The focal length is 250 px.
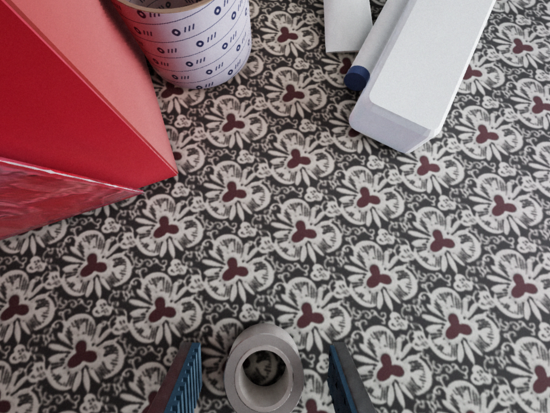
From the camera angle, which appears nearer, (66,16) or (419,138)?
(66,16)

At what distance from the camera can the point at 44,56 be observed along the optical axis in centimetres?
6.3

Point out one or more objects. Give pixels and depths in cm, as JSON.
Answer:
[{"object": "white marker", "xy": [386, 25], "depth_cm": 16.6}, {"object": "white rectangular case", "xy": [409, 72], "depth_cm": 14.6}, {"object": "small tape roll", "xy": [244, 399], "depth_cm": 12.6}]

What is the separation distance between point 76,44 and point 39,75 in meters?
0.017

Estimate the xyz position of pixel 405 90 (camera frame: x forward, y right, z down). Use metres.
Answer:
(0.144, 0.075, -0.067)

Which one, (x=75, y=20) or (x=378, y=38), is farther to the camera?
(x=378, y=38)

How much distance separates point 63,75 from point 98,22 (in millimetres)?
60

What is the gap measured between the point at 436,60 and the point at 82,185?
0.678 ft

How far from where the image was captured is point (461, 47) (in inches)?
5.91

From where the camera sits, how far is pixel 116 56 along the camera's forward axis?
11.4 cm

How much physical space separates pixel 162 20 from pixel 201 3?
0.070 feet

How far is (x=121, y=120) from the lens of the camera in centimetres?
9.6

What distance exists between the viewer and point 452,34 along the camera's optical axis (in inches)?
5.96

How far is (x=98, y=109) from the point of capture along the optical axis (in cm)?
8.7

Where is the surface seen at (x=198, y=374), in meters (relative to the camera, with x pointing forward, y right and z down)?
(0.127, -0.038, 0.081)

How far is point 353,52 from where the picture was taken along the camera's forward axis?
18.1cm

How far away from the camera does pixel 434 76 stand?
0.480ft
